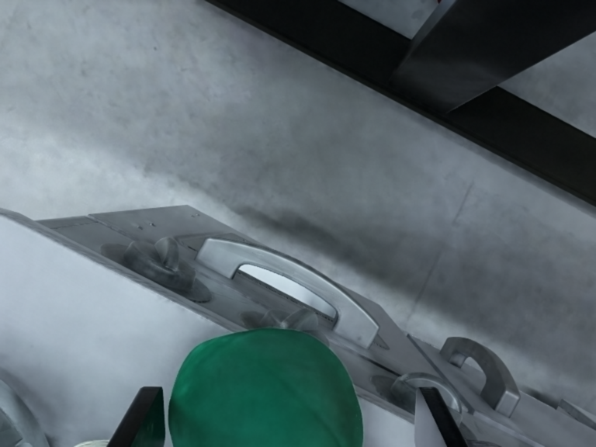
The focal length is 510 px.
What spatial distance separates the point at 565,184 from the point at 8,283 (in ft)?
2.003

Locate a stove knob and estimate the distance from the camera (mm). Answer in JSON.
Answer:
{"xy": [182, 276], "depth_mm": 244}

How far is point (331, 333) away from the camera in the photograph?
318 millimetres

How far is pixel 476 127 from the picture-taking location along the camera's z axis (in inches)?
24.24

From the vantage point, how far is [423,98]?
0.600m

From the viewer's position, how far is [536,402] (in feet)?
1.542

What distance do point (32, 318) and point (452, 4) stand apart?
337 millimetres

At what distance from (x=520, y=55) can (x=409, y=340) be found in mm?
248

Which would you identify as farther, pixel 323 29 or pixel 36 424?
pixel 323 29

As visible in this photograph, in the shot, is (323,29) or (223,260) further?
(323,29)

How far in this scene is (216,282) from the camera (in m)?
0.299

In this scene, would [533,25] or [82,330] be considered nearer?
[82,330]

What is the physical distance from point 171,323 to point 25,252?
65 mm

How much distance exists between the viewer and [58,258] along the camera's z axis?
205 millimetres

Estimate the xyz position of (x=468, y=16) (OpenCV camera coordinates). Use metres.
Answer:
(0.122, -0.148, 0.369)

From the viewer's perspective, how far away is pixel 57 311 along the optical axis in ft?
0.676

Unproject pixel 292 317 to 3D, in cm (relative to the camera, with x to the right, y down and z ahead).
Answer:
(-0.3, 4.5, 24.7)

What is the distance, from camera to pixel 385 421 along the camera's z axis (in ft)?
0.694
